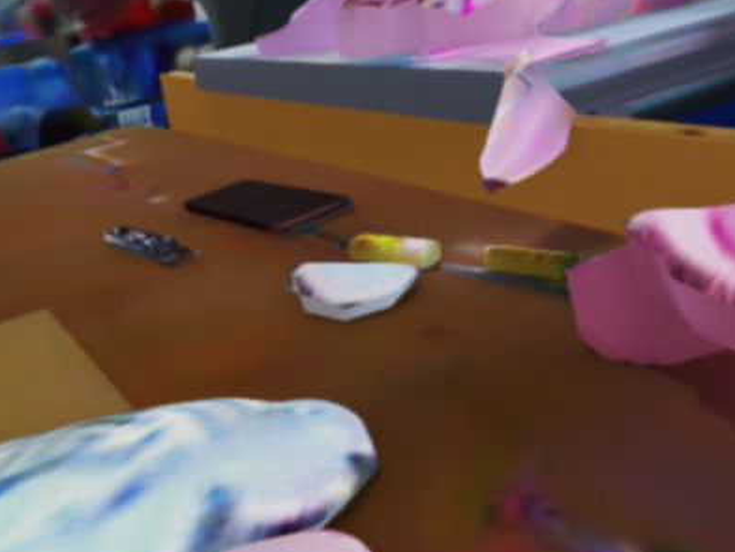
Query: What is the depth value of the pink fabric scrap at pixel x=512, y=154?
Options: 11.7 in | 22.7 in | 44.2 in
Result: 22.7 in
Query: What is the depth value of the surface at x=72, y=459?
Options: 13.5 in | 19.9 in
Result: 13.5 in
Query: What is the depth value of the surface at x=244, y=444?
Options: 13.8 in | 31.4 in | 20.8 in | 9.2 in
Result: 13.8 in
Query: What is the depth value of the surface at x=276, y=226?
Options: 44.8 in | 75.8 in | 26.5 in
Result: 26.5 in
